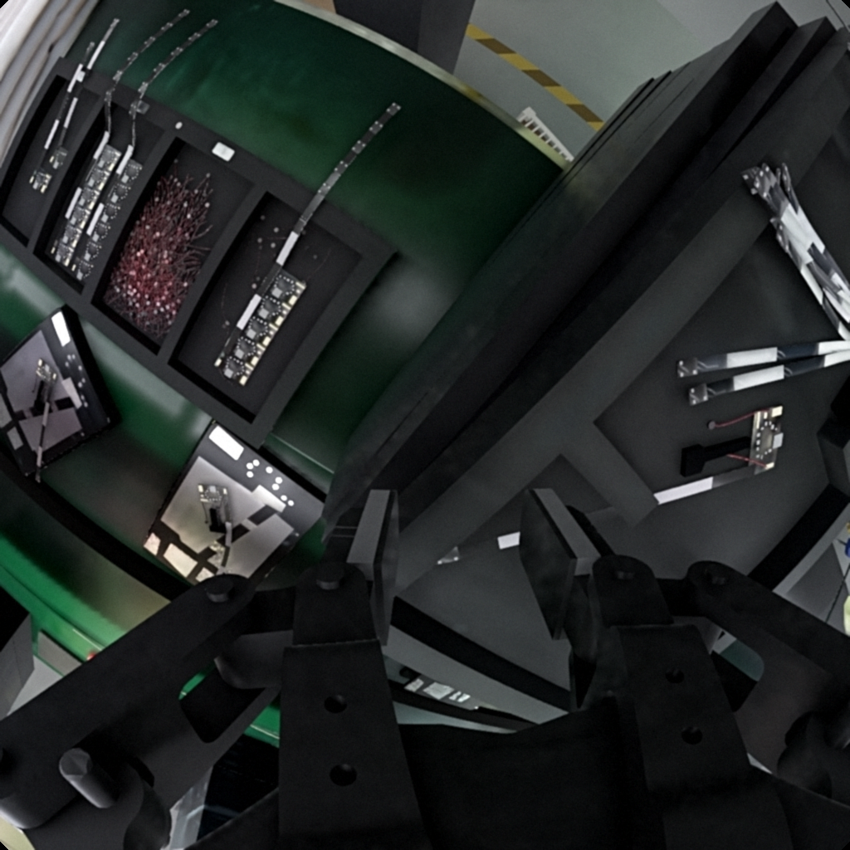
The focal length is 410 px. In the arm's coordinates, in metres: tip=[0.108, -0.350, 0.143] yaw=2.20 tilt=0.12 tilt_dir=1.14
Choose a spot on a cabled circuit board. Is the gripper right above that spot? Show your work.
Cabled circuit board: at (694, 460)
Going straight down, the gripper lands at: (435, 416)
Error right in the image ≈ 0.113 m
Error up in the image ≈ -0.006 m
Image right, in the arm's axes = (cos(yaw), sin(yaw)) = (cos(2.20), sin(2.20)) = (-0.589, 0.808)
Image up, in the arm's axes = (-sin(yaw), cos(yaw)) = (-0.808, -0.589)
Move = error right × image right + error up × image up = 0.113 × (-0.589, 0.808) + (-0.006) × (-0.808, -0.589) = (-0.062, 0.095) m
Goal = tip + move = (0.108, -0.350) + (-0.062, 0.095) = (0.046, -0.255) m
Length of the move = √((-0.062)² + 0.095²) = 0.113 m
Lined up (within 0.02 m)? 0.113 ≥ 0.02, so no
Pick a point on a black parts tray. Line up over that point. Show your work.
Black parts tray: at (255, 233)
Going straight down, the gripper lands at: (435, 416)
Error right in the image ≈ -0.145 m
Error up in the image ≈ 0.110 m
Image right, in the arm's axes = (cos(yaw), sin(yaw)) = (cos(2.20), sin(2.20)) = (-0.589, 0.808)
Image up, in the arm's axes = (-sin(yaw), cos(yaw)) = (-0.808, -0.589)
Move = error right × image right + error up × image up = -0.145 × (-0.589, 0.808) + 0.110 × (-0.808, -0.589) = (-0.003, -0.182) m
Goal = tip + move = (0.108, -0.350) + (-0.003, -0.182) = (0.105, -0.532) m
Length of the move = √((-0.003)² + (-0.182)²) = 0.182 m
Lined up to begin with (within 0.02 m)? 0.182 ≥ 0.02, so no
